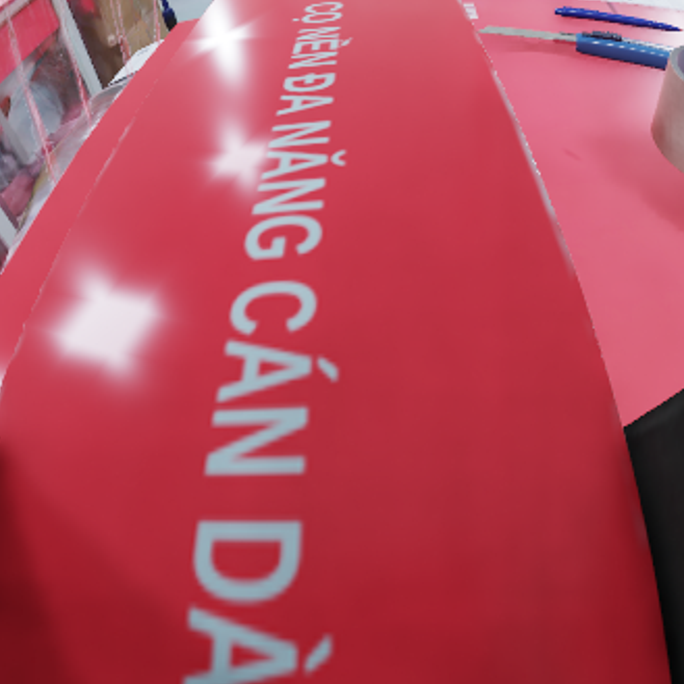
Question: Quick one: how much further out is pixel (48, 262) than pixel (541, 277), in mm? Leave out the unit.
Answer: 149

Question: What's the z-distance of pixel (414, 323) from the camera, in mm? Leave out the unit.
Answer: 68

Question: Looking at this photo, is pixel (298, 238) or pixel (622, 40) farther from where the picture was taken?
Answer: pixel (622, 40)

